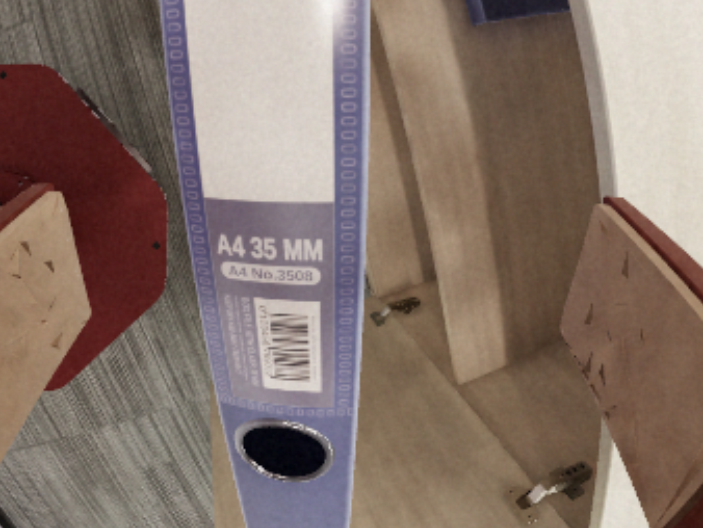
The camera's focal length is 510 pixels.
What's the z-distance of the surface at (425,383) from the camera?
1: 827 millimeters
2: 1235 millimeters
1
The blue folder at (300,23) and the surface at (342,246): which one is nearer to the camera?
1: the blue folder at (300,23)
2: the surface at (342,246)
1
Tell me how much more distant the surface at (381,335) is than the surface at (213,327).
1: 371 millimeters
2: 578 millimeters
3: 900 millimeters
3
What's the z-distance of the surface at (331,437) from the camera?
1: 73 millimeters
2: 41 millimeters
3: 130 millimeters
3
What depth would a depth sensor at the camera report for the surface at (502,7)?
1: 953 millimeters
2: 592 millimeters
2
